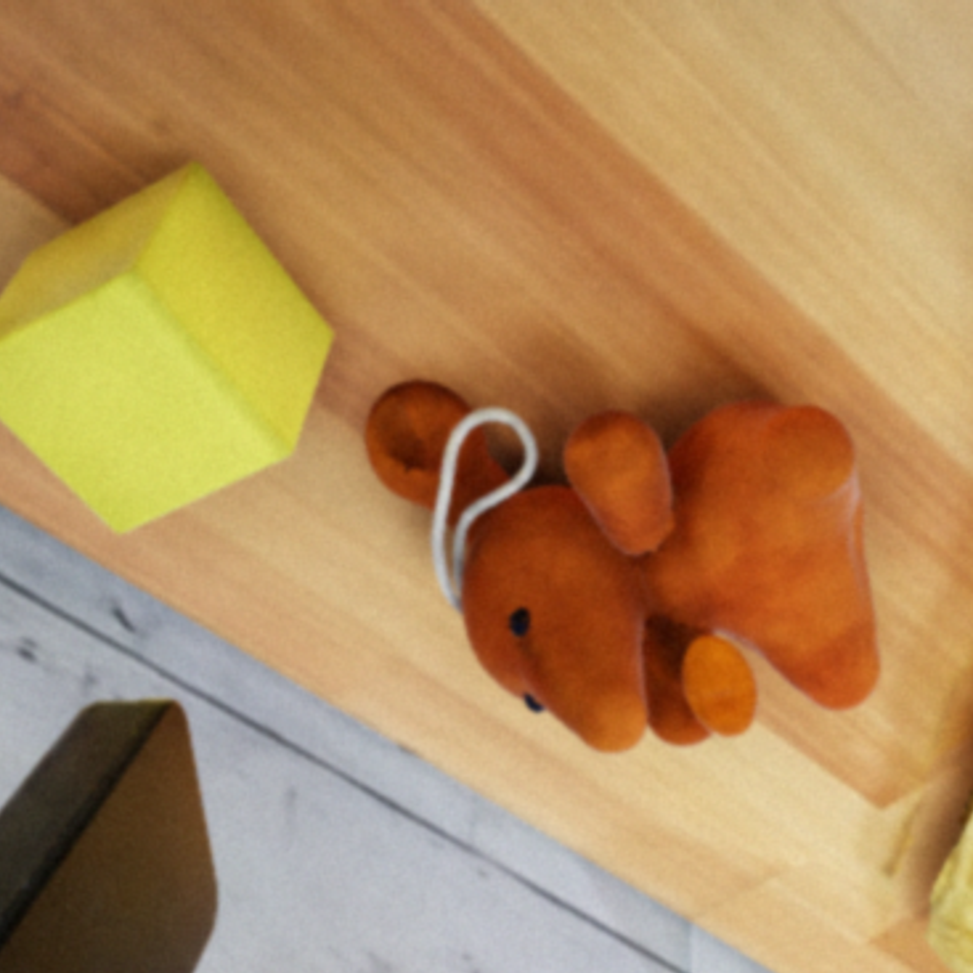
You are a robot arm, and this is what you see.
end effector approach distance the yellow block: 2.1 inches
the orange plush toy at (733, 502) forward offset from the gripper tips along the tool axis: 2.6 inches
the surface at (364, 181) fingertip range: 3.9 inches
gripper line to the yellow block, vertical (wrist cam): Up 0.8 inches
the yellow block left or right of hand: Left
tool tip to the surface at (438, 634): 4.8 inches
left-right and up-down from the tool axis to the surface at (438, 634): Left 1.8 inches; down 1.7 inches
